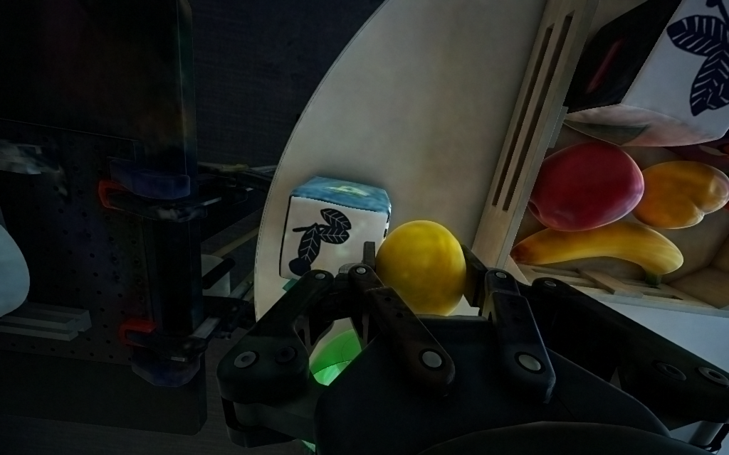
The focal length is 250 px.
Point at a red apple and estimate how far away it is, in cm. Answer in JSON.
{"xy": [593, 175], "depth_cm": 19.3}
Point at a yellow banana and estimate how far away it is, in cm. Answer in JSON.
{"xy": [527, 252], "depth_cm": 25.1}
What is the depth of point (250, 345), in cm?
7.2
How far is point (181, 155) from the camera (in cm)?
27.2
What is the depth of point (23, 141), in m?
0.26
